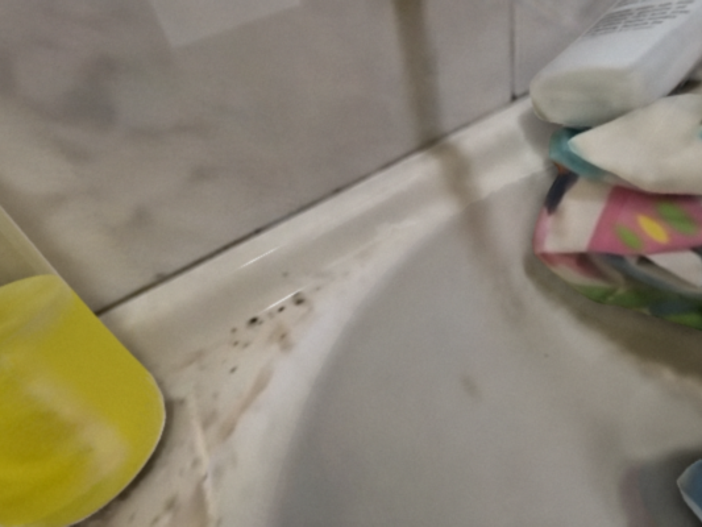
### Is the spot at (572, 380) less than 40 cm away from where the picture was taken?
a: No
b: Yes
b

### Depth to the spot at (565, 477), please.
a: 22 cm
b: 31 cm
a

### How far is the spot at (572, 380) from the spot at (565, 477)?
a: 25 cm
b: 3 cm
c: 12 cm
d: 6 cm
d

